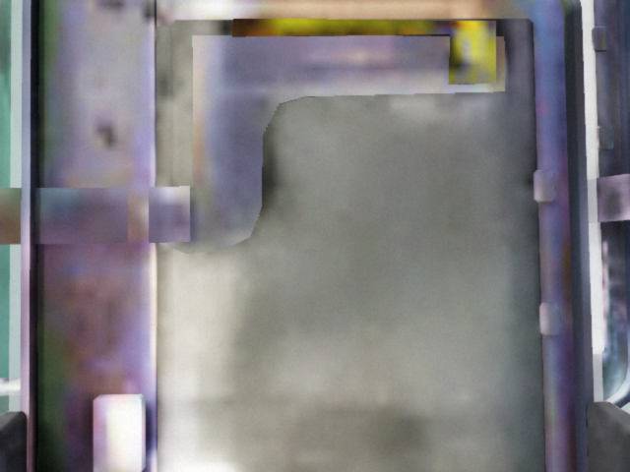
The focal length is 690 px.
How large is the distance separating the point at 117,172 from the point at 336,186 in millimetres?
36

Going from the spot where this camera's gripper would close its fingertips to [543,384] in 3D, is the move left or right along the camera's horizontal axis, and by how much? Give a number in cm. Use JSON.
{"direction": "right", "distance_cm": 3.8}

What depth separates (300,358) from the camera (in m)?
0.112

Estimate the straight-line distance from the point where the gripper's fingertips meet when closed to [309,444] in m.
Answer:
0.002

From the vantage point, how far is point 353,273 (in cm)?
11.3

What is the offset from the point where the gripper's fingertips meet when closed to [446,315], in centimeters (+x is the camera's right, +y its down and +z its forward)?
(2.2, -1.9, 0.2)

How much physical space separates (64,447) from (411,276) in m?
0.062

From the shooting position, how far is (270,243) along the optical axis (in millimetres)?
113

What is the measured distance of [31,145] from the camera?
11.0 cm

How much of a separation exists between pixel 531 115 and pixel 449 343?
40 millimetres

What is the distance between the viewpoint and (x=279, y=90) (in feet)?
0.372

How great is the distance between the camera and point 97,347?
11.1cm

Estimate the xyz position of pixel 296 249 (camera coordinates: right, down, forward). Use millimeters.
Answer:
(-3, 2, 113)

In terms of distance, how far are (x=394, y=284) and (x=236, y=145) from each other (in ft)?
0.113

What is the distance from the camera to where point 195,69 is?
0.113m

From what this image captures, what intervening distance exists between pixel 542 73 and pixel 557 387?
0.172 ft

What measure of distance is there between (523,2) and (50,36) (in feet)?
0.258

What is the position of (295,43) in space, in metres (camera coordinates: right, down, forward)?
(-0.003, -0.032, 0.114)

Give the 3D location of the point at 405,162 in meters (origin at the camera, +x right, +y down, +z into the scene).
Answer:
(0.015, -0.012, 0.114)

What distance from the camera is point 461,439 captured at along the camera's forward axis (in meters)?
0.112

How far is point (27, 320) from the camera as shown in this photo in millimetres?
108
